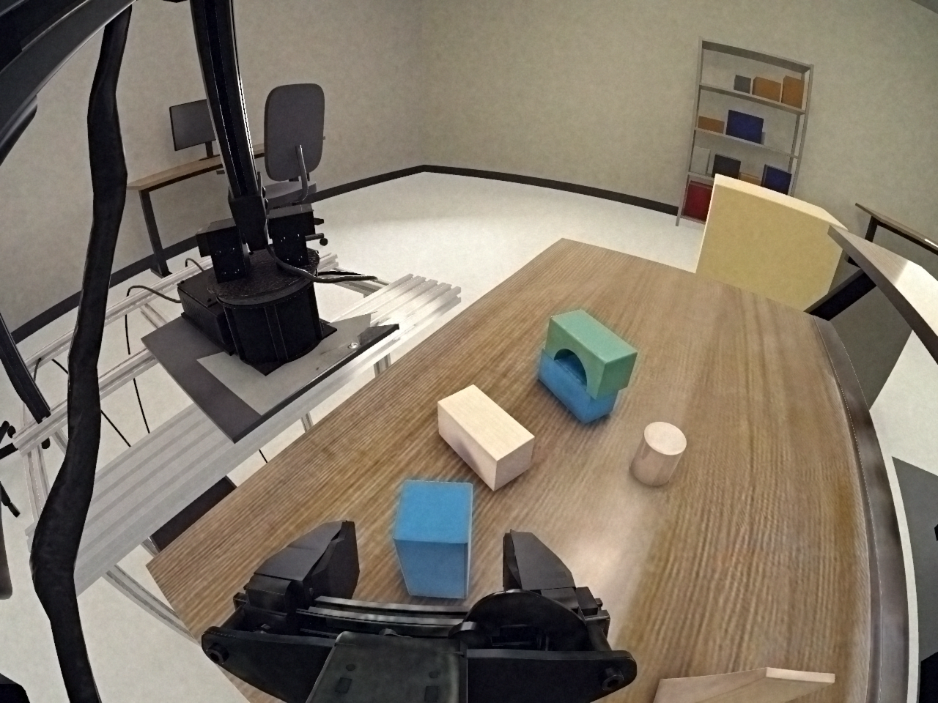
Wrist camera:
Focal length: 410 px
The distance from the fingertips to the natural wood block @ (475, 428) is 109 mm.
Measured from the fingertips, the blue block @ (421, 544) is 12 mm away.
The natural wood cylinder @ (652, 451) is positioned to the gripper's right.
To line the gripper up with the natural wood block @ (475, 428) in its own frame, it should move 19 mm to the right and 30 mm up.
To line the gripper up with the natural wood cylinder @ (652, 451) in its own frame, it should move 123 mm to the right and 16 mm up.
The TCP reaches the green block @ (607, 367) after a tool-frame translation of 100 mm to the right, 66 mm up and 108 mm forward.
